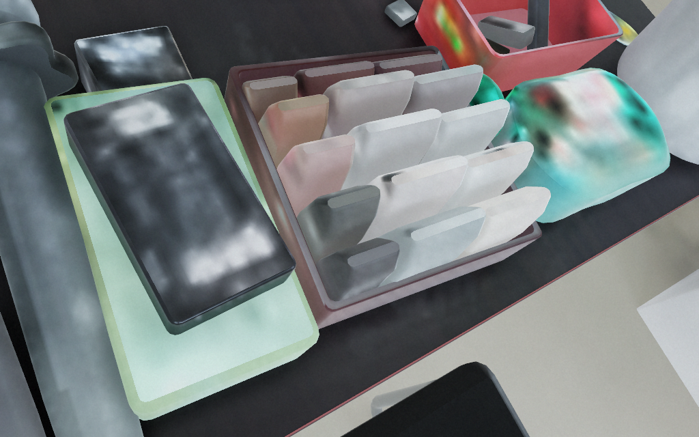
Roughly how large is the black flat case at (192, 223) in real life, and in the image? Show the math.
Real size ≈ 10.6 cm
Opposite edges: (127, 97), (236, 306)
Size in the image = √((236 − 127)² + (306 − 97)²) = 236 px
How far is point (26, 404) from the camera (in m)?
0.195
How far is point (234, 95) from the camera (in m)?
0.278
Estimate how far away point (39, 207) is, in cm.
21.4
